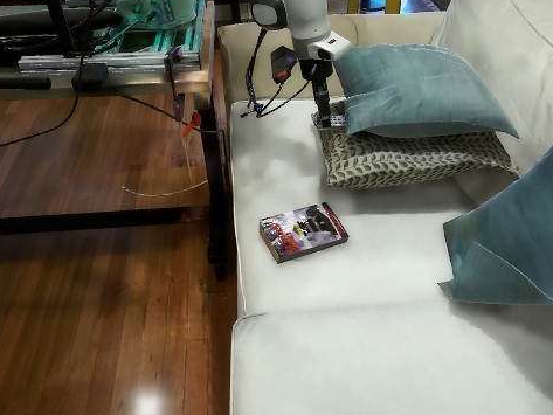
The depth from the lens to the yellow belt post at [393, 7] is 2.0 metres.
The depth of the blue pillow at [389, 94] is 1.1 metres.
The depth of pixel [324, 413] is 0.8 metres.
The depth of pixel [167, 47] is 1.3 metres.
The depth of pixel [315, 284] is 1.0 metres.
